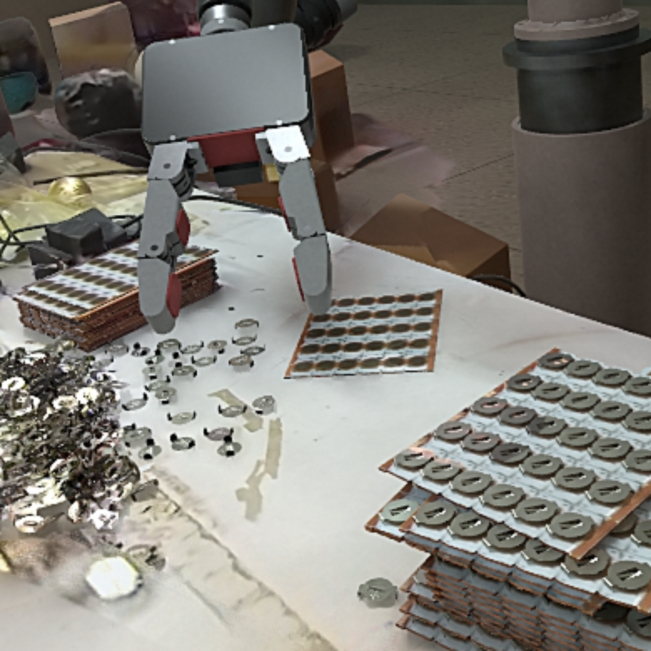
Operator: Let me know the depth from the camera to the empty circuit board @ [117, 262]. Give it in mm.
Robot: Approximately 966 mm
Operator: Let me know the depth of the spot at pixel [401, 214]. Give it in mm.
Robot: Approximately 2293 mm
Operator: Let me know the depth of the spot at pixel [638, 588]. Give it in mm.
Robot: Approximately 405 mm
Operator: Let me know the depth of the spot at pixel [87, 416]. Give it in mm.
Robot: Approximately 765 mm
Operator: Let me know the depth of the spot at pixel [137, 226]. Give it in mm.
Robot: Approximately 1096 mm
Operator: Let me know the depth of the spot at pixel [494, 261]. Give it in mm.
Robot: Approximately 1990 mm
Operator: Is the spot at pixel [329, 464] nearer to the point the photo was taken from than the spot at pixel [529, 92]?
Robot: Yes
